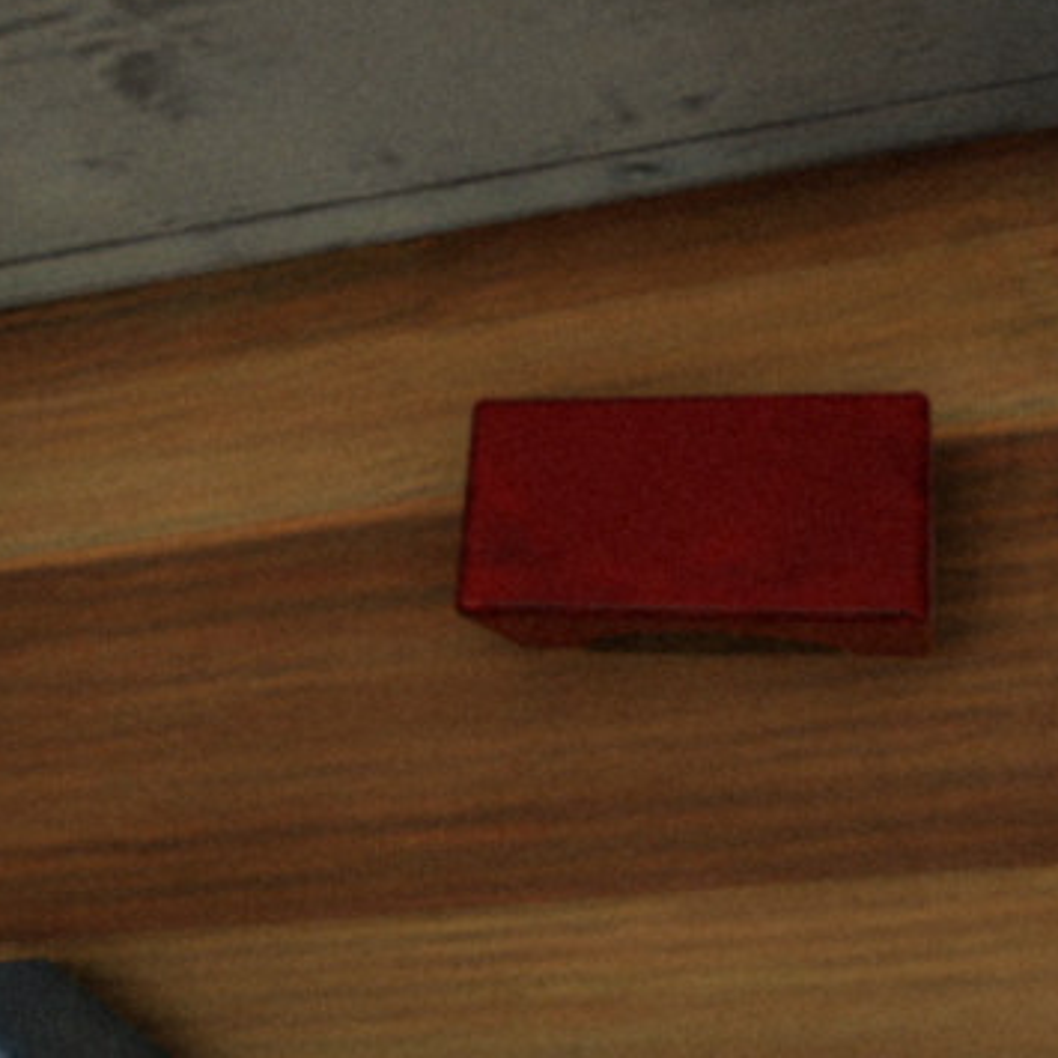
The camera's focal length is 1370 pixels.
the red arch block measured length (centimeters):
6
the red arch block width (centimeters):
3
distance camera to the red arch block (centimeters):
17
